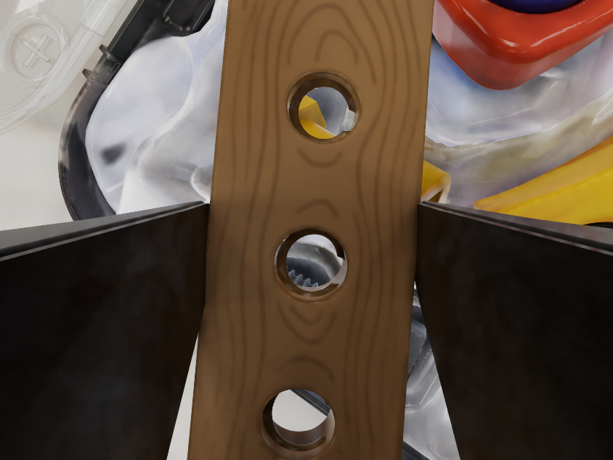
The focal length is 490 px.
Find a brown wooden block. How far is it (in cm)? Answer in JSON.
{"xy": [274, 201], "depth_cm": 9.2}
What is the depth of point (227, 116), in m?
0.093
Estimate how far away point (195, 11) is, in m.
0.168
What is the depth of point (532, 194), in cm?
13.4
